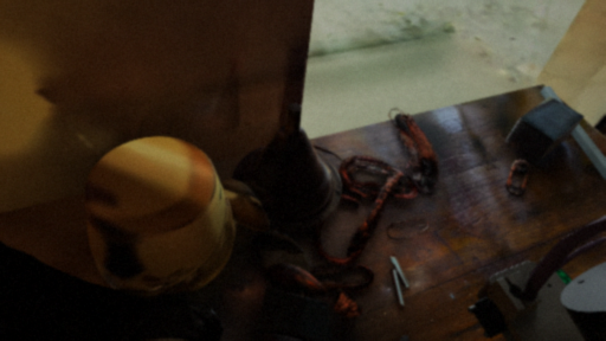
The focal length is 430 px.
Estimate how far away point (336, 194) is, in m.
0.773
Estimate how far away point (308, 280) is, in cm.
63.3
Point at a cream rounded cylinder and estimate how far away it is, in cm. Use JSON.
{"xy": [148, 204], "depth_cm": 56.4}
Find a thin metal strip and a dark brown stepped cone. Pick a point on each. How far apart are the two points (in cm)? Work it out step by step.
Thin metal strip: at (406, 282), depth ≈ 70.3 cm
Dark brown stepped cone: at (289, 197), depth ≈ 71.6 cm
Offset in the image plane ≈ 23.9 cm
Depth offset = 71.6 - 70.3 = 1.3 cm
Total distance = sqrt(offset in the image plane^2 + depth offset^2) = sqrt(23.9^2 + 1.3^2) = 23.9 cm
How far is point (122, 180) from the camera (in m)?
0.584
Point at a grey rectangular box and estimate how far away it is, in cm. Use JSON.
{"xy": [542, 140], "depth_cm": 88.3}
